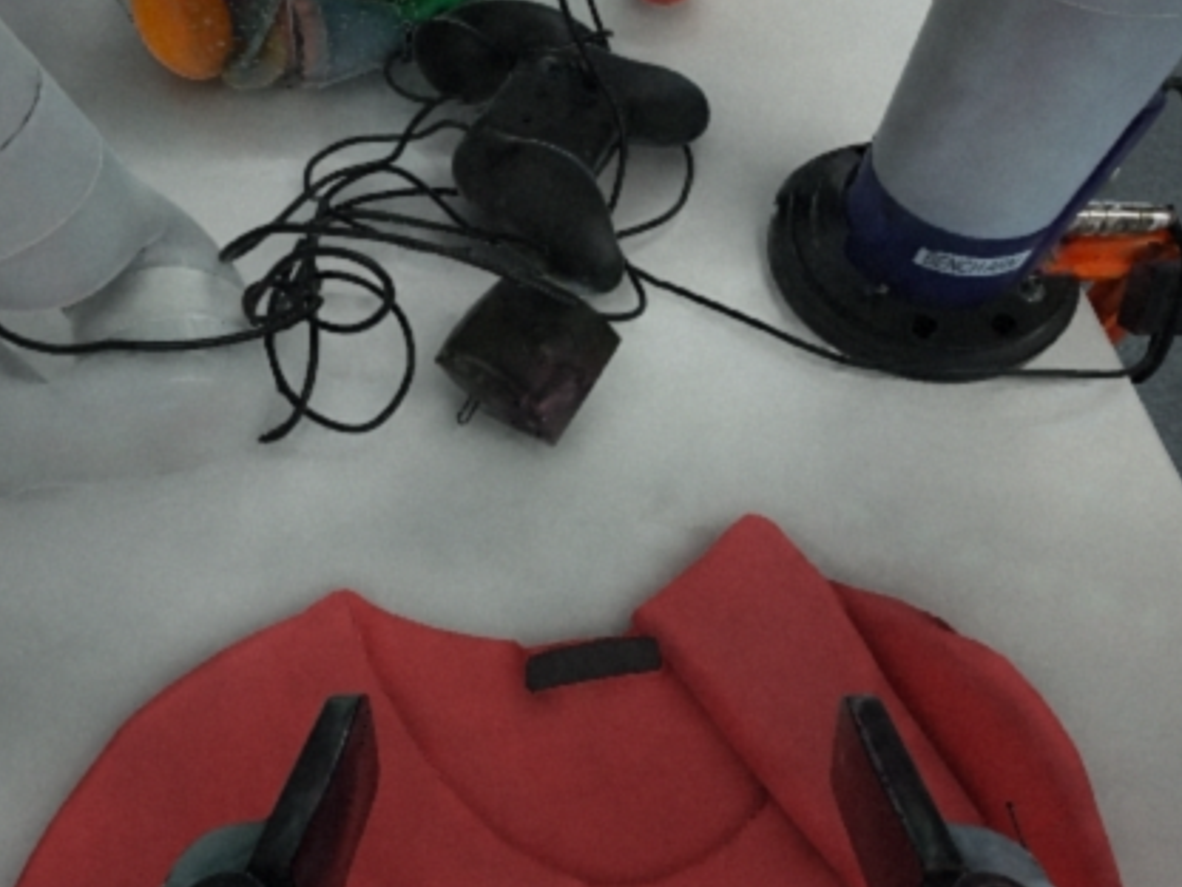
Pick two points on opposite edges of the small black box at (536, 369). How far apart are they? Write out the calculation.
True size ≈ 6.6 cm
Edge pixels: (457, 320), (585, 400)
Size in the image = √((585 - 457)² + (400 - 320)²) = 151 px
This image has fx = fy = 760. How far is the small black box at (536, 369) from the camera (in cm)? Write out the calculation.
Depth = focal length × true size / size in the image = 760 × 6.6 / 151 = 33.2 cm
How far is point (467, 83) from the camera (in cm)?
43.9
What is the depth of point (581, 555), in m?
0.325
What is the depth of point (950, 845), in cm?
10.7
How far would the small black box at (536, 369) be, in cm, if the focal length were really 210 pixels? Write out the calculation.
Depth = focal length × true size / size in the image = 210 × 6.6 / 151 = 9.2 cm
